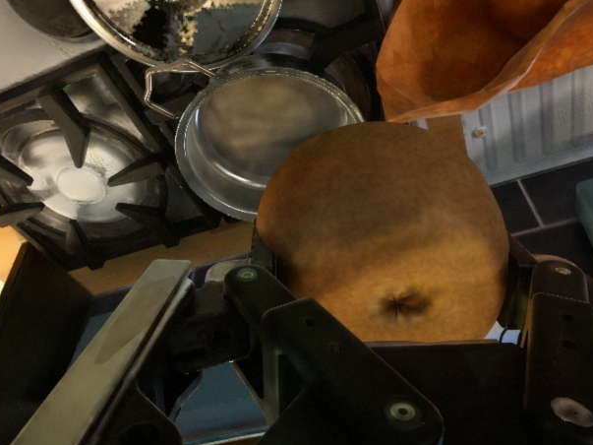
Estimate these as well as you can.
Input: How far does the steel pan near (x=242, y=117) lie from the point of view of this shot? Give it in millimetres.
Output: 268
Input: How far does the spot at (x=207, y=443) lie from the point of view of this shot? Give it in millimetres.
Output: 254
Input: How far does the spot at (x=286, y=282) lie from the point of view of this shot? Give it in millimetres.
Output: 134
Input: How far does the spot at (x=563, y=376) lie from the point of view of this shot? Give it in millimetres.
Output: 82
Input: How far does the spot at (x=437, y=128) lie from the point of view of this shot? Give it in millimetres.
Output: 321
